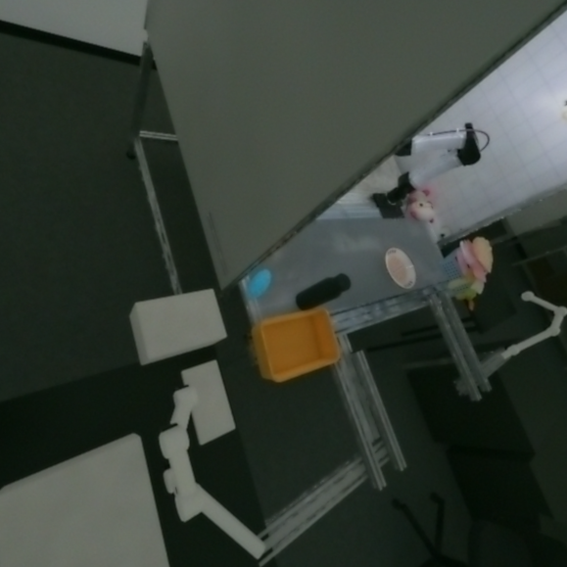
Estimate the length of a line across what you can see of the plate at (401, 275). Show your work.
Actual size ≈ 19.9 cm
Edge pixels: (390, 246), (411, 288)
Size in the image = sqrt((411 - 390)^2 + (288 - 246)^2) = 47 px
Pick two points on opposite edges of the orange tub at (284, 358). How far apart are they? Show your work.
Actual size ≈ 16.5 cm
Edge pixels: (288, 314), (302, 374)
Size in the image = sqrt((302 - 288)^2 + (374 - 314)^2) = 62 px
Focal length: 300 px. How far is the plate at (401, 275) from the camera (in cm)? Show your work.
Depth = focal length * actual size / size in the image = 300 * 19.9 / 47 = 127.0 cm
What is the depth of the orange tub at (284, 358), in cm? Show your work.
Depth = focal length * actual size / size in the image = 300 * 16.5 / 62 = 79.8 cm
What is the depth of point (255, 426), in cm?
153.3
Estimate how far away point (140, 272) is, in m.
1.504
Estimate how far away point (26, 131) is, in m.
1.458
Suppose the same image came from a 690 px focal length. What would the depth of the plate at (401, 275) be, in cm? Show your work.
Depth = focal length * actual size / size in the image = 690 * 19.9 / 47 = 292.1 cm
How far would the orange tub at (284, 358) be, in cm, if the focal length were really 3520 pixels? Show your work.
Depth = focal length * actual size / size in the image = 3520 * 16.5 / 62 = 936.8 cm
